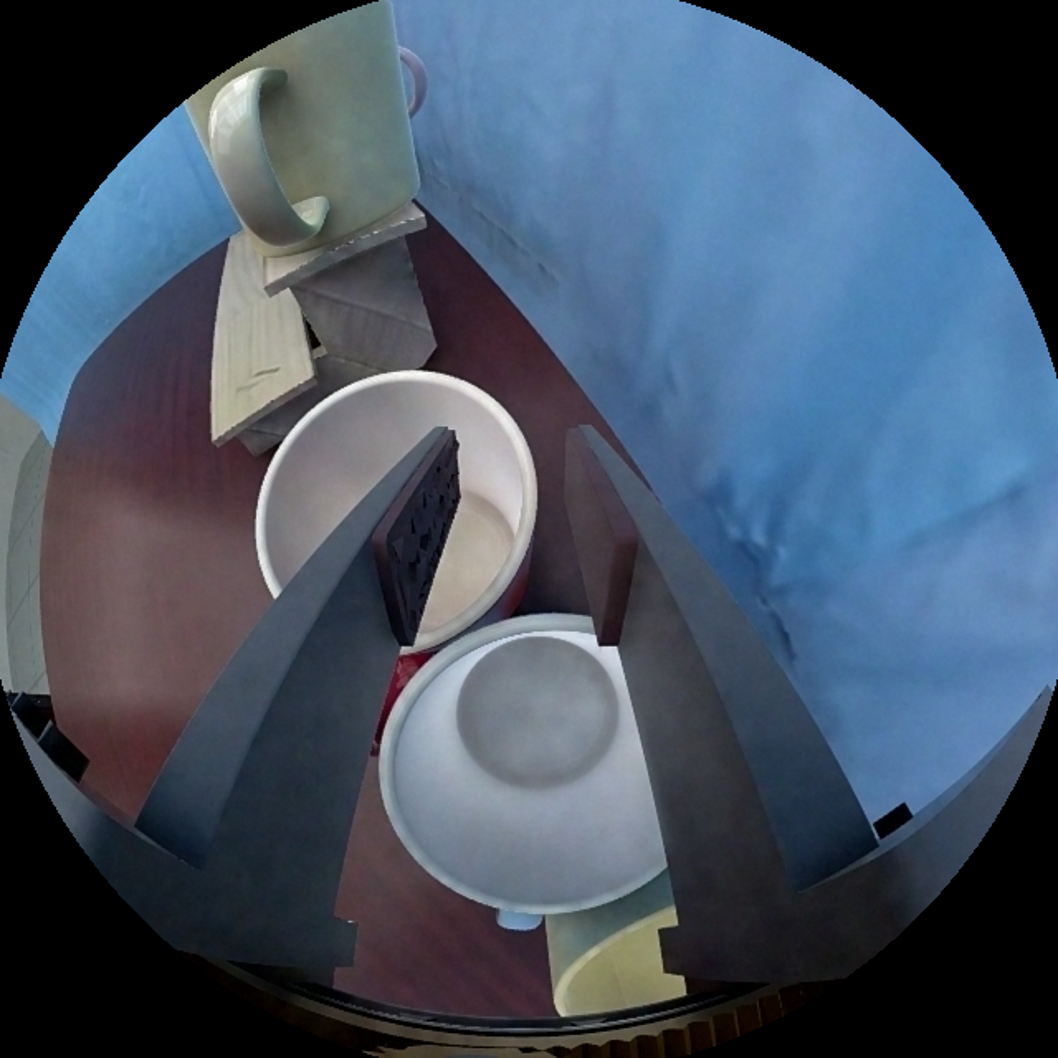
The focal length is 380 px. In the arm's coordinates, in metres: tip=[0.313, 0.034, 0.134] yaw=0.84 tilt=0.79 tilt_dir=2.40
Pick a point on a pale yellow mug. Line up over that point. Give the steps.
Pale yellow mug: at (303, 164)
Going straight down, the gripper lands at: (516, 535)
Offset right in the picture ~ -0.070 m
Offset up in the picture ~ 0.093 m
Picture right, in the arm's axes = (cos(yaw), sin(yaw)) = (cos(0.84), sin(0.84)) = (0.667, 0.745)
Picture up, in the arm's axes = (-sin(yaw), cos(yaw)) = (-0.745, 0.667)
Move = offset right * picture right + offset up * picture up = -0.070 * (0.667, 0.745) + 0.093 * (-0.745, 0.667) = (-0.116, 0.010) m
New position = tip + move = (0.313, 0.034) + (-0.116, 0.010) = (0.197, 0.044) m
Distance to move = sqrt((-0.116)**2 + 0.010**2) = 0.116 m
Lined up to begin with (within 0.02 m)? 0.116 >= 0.02, so no
